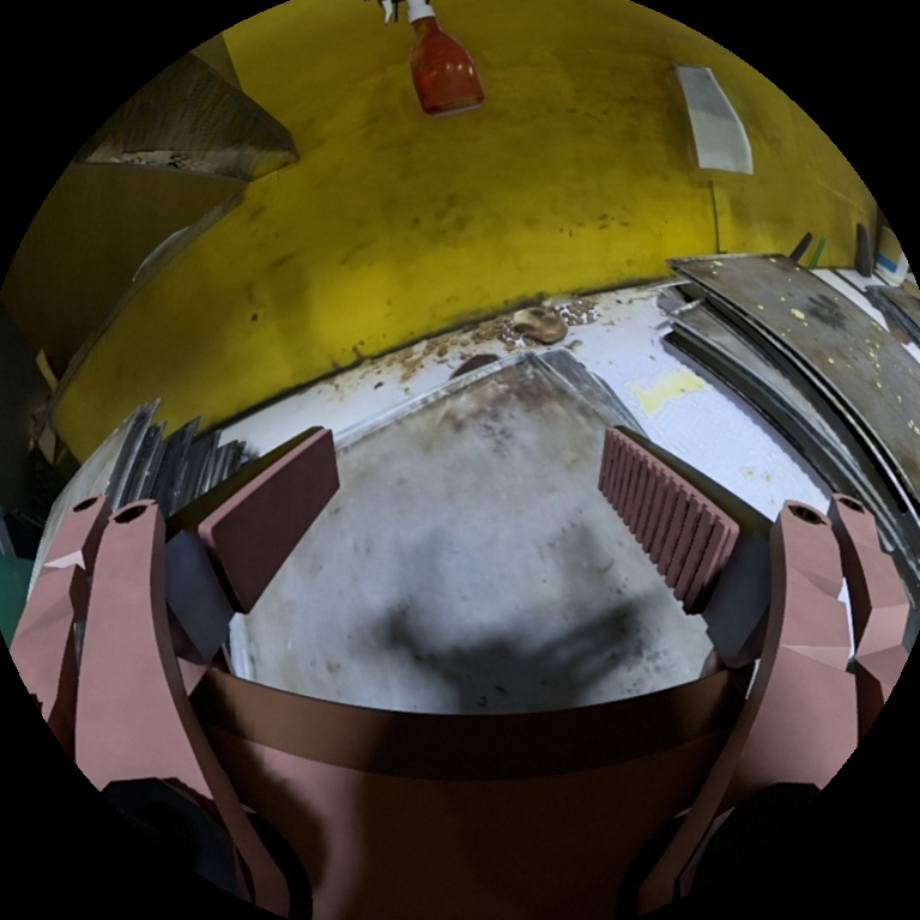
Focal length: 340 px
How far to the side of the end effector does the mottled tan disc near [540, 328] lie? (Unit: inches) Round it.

right by 4

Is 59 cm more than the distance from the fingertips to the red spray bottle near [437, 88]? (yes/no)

Yes

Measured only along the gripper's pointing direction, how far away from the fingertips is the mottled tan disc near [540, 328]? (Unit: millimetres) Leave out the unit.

330

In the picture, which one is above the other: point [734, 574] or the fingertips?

The fingertips

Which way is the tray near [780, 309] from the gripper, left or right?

right

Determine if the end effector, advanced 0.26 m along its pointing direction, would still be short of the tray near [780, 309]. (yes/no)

No

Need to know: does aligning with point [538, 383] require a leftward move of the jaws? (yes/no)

No

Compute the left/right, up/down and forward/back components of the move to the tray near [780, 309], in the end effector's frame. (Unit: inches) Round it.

right by 14 / up by 4 / forward by 8

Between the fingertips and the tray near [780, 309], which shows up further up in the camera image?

The tray near [780, 309]

